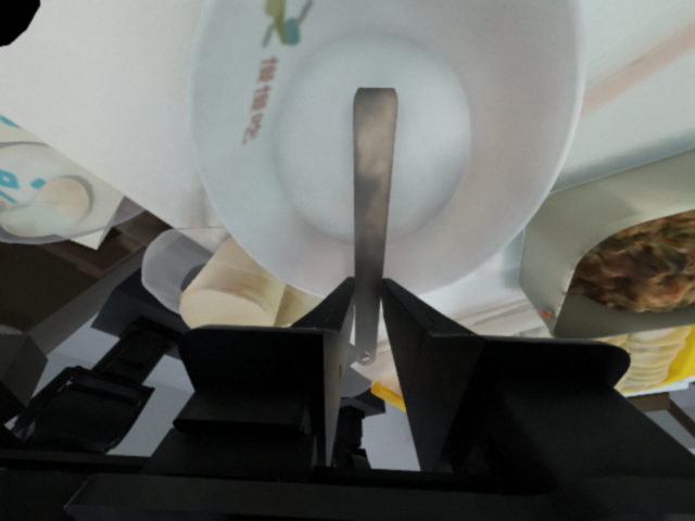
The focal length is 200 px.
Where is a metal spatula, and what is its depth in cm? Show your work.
Position in the image: (375, 134)
Opposite edges: (375, 88), (375, 351)
Span in the image = 351 - 88 = 263 px
Real span ~ 13.5 cm
Distance = focal length * real span / span in the image = 200 * 13.5 / 263 = 10.3 cm
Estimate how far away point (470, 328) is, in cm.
24.1
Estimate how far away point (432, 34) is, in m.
0.079
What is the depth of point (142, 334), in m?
0.275
